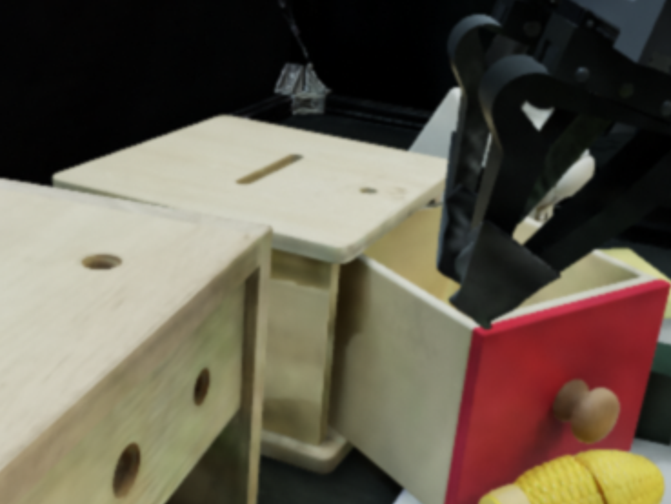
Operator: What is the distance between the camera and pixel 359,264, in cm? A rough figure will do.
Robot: 42
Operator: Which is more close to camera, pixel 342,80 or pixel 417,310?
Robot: pixel 417,310
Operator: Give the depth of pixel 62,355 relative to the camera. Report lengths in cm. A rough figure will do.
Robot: 26
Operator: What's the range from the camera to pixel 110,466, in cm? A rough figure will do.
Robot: 27
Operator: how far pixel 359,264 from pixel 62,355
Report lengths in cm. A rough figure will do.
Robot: 18
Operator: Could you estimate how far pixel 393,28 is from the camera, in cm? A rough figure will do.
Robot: 101
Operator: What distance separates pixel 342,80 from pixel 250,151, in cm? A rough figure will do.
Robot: 56
